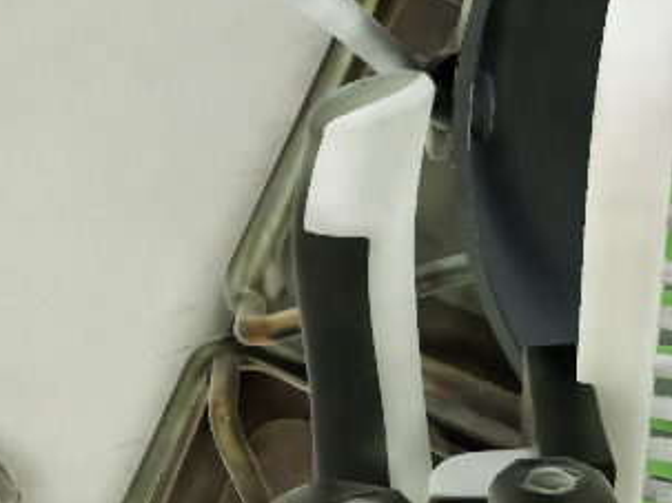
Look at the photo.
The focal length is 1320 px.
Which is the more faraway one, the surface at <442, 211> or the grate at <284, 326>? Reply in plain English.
Of the surface at <442, 211> and the grate at <284, 326>, the one with the larger depth is the surface at <442, 211>.
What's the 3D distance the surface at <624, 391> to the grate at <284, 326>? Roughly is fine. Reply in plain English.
The direct distance between the surface at <624, 391> and the grate at <284, 326> works out to 18 centimetres.
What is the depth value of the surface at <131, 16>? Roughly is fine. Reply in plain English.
The distance from the camera to the surface at <131, 16> is 34 centimetres.
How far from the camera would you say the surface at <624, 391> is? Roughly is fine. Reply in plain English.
From where the picture was taken, the surface at <624, 391> is about 15 centimetres away.
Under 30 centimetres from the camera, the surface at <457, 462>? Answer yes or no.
Yes
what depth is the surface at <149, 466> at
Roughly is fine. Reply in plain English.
Along the camera's viewing axis, the surface at <149, 466> is 37 centimetres out.
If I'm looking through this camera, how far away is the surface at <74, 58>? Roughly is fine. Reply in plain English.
The camera is separated from the surface at <74, 58> by 34 centimetres.
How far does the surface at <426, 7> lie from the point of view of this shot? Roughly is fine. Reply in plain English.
The distance between the lens and the surface at <426, 7> is 35 centimetres.
